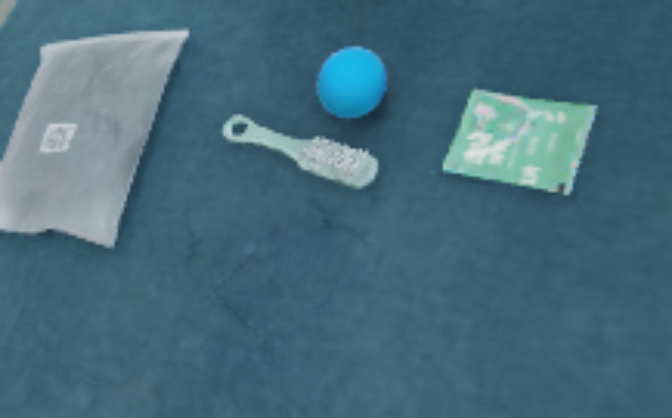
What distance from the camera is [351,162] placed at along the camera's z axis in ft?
1.781

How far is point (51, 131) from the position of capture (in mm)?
593

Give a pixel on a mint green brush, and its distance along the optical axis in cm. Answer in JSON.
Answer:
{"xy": [317, 159], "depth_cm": 54.6}

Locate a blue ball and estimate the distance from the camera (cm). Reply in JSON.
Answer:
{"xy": [345, 97], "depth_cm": 54.1}

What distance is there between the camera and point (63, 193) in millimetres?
550

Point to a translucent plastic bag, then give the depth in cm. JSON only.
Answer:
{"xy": [66, 100], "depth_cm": 61.3}

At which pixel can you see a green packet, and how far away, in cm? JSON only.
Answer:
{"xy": [534, 153], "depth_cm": 54.2}

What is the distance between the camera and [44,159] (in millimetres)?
575

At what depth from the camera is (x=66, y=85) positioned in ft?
2.051
